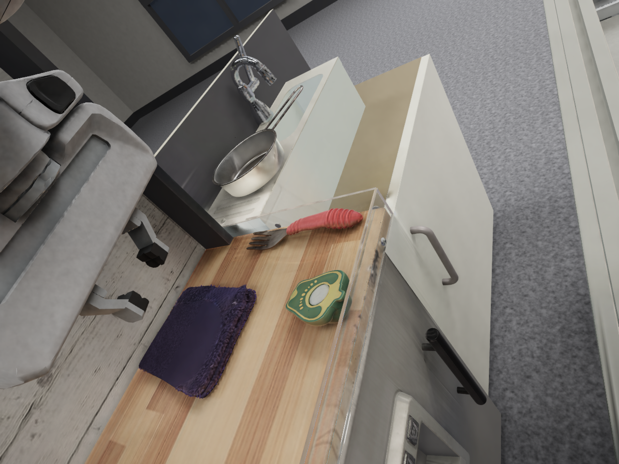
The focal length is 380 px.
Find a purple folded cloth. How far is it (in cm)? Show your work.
Position in the image: (218, 315)
Endpoints: (171, 385), (227, 287)
Size in pixels = sqrt((227 - 171)^2 + (385 - 287)^2) = 113 px
Real size ≈ 9.6 cm
Distance from the camera = focal length * real size / size in pixels = 380 * 9.6 / 113 = 32.3 cm
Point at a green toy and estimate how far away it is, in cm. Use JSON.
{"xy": [310, 308], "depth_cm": 27.6}
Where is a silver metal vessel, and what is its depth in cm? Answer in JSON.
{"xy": [248, 164], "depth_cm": 51.6}
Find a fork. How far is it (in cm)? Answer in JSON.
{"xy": [329, 219], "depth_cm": 34.2}
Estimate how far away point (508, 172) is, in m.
0.97
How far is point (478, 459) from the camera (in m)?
0.49
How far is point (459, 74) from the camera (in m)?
1.40
